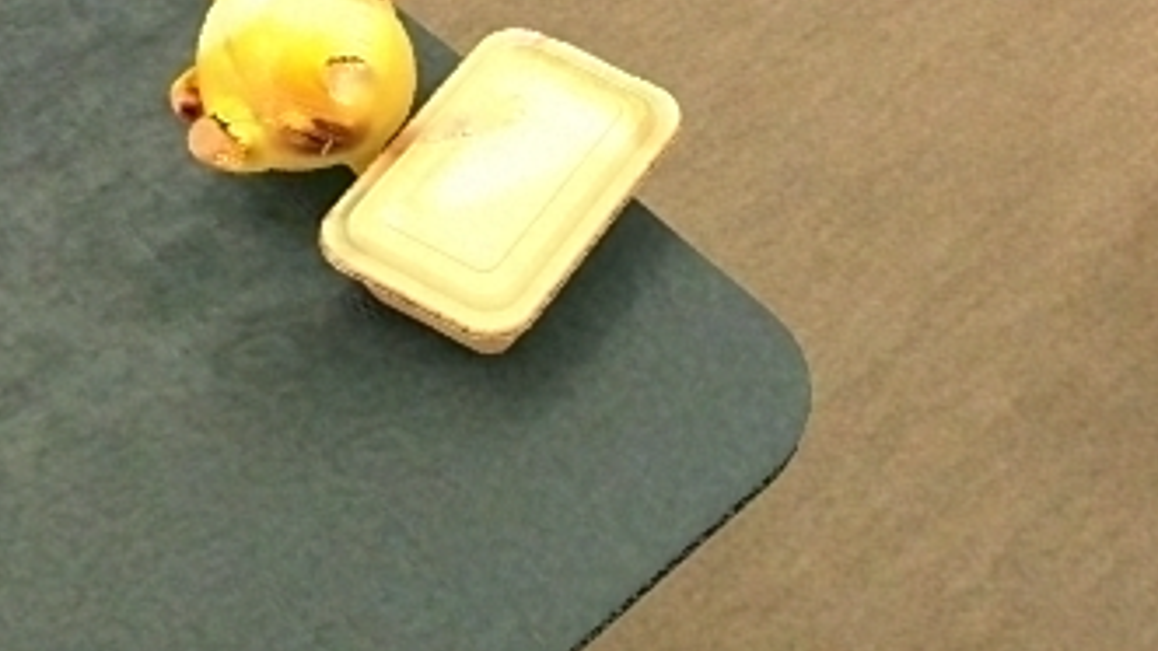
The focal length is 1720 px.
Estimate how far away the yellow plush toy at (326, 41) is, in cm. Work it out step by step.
True size ~ 11.6 cm
Endpoints: (206, 14), (412, 61)
Size in the image = sqrt((412 - 206)**2 + (61 - 14)**2) = 211 px
Distance = focal length * true size / size in the image = 1720 * 11.6 / 211 = 94.6 cm
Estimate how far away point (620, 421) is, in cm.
90.2
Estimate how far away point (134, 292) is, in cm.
96.0
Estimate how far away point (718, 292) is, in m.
0.947
